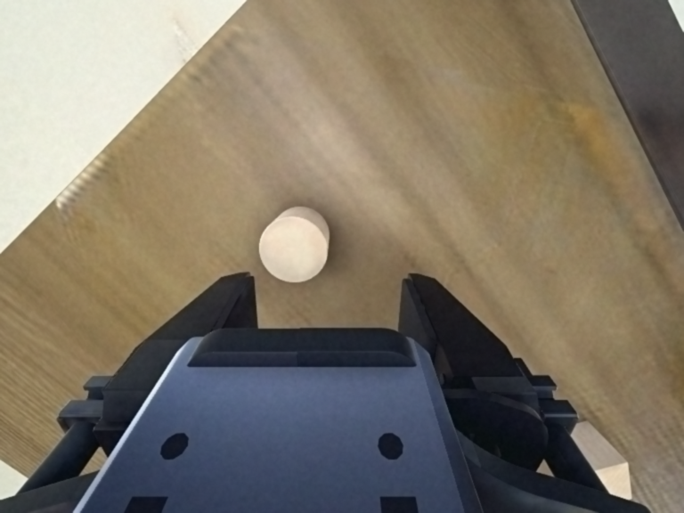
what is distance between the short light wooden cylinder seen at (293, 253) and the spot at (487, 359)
about 9.0 centimetres
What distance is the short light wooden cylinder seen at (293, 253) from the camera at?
about 13.4 centimetres
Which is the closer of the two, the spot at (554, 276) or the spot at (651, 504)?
the spot at (554, 276)
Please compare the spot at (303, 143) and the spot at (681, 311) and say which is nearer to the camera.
the spot at (303, 143)
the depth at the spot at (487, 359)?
about 6.2 centimetres
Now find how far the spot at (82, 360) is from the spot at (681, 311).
about 34.7 centimetres
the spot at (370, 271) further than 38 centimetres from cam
no
